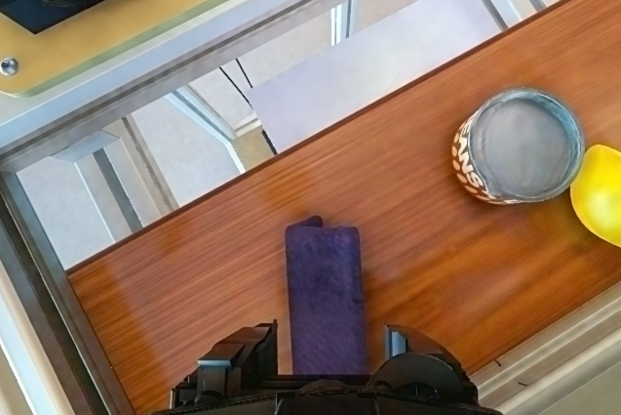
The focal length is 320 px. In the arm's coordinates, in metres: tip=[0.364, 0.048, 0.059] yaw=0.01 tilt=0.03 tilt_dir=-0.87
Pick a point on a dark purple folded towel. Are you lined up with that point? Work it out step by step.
Dark purple folded towel: at (336, 287)
Spot straight below the gripper: (333, 337)
Error right in the picture ≈ 0.001 m
Error up in the picture ≈ 0.026 m
Picture right, in the arm's axes = (cos(yaw), sin(yaw)) = (cos(0.01), sin(0.01)) = (1.000, 0.010)
Picture up, in the arm's axes = (-sin(yaw), cos(yaw)) = (-0.010, 1.000)
Move = error right × picture right + error up × picture up = 0.001 × (1.000, 0.010) + 0.026 × (-0.010, 1.000) = (0.001, 0.026) m
Goal = tip + move = (0.364, 0.048) + (0.001, 0.026) = (0.365, 0.074) m
Distance to move = √(0.001² + 0.026²) = 0.026 m
Lined up (within 0.02 m)? 0.026 ≥ 0.02, so no
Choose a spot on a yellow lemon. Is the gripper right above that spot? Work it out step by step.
Yellow lemon: at (599, 192)
Spot straight below the gripper: (333, 337)
Error right in the picture ≈ 0.148 m
Error up in the picture ≈ 0.076 m
Picture right, in the arm's axes = (cos(yaw), sin(yaw)) = (cos(0.01), sin(0.01)) = (1.000, 0.010)
Picture up, in the arm's axes = (-sin(yaw), cos(yaw)) = (-0.010, 1.000)
Move = error right × picture right + error up × picture up = 0.148 × (1.000, 0.010) + 0.076 × (-0.010, 1.000) = (0.147, 0.077) m
Goal = tip + move = (0.364, 0.048) + (0.147, 0.077) = (0.511, 0.125) m
Distance to move = √(0.147² + 0.077²) = 0.166 m
Lined up (within 0.02 m)? 0.166 ≥ 0.02, so no
